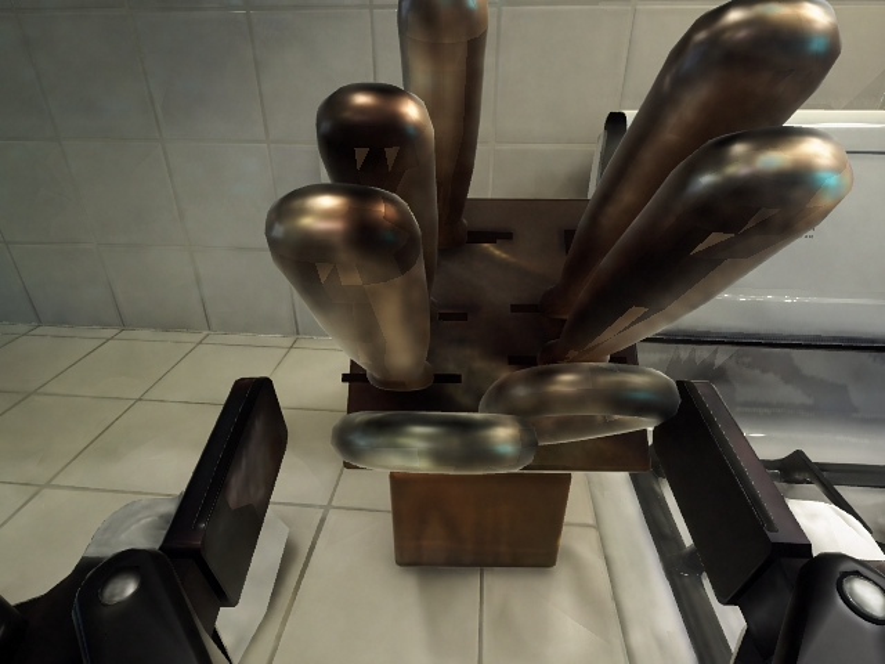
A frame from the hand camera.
If you compare pixel (555,58) and pixel (451,650), the one nearest the gripper jaws is pixel (451,650).
The distance between the lens and pixel (801,490) is 38.6 cm.
